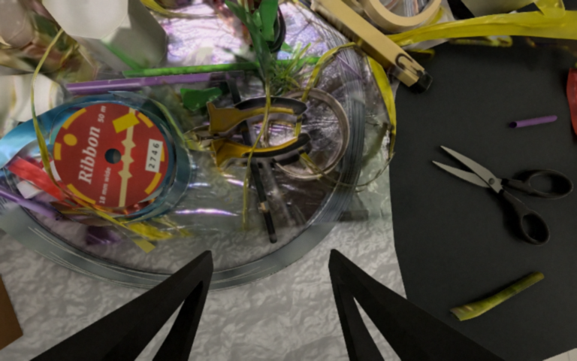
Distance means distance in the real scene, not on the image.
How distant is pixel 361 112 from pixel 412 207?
0.385ft

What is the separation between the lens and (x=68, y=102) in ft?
0.49

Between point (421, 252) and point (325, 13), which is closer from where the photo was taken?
point (325, 13)

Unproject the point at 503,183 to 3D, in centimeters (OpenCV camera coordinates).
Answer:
(23.6, 0.4, 19.6)

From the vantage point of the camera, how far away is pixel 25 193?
6.23 inches

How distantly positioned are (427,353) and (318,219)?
0.14 metres

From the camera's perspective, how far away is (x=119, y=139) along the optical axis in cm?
13.7

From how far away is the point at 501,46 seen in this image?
0.20 m

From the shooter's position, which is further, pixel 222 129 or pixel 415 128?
pixel 415 128

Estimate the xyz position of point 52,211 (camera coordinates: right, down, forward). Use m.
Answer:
(-0.214, 0.028, 0.162)

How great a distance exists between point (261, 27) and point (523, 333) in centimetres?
43.8

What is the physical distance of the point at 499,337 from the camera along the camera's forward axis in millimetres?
214

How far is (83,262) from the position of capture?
0.545 feet

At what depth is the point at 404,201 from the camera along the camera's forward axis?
7.71 inches

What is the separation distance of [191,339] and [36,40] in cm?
24.8

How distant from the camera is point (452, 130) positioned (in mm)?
197
